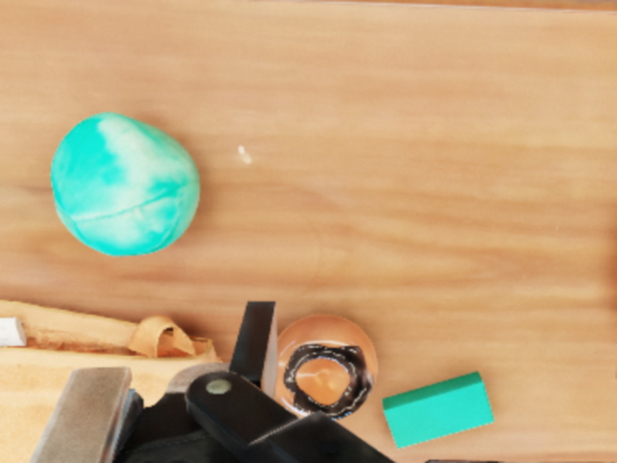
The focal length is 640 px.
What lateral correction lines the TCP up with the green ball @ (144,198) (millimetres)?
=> Left: 109mm
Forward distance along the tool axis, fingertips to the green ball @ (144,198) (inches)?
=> 4.3in
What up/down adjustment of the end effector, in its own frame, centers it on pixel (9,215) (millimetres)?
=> Down: 27mm
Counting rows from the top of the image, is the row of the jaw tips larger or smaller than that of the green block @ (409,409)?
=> Smaller
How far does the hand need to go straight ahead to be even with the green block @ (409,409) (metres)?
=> 0.155m
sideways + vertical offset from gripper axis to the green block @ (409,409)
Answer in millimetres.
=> Right: 18mm; down: 139mm
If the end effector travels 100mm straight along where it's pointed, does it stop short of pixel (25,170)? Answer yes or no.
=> Yes
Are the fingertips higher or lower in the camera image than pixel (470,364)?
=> Higher
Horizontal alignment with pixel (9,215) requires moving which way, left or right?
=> Left
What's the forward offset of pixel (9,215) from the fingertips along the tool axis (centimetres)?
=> 16.9cm
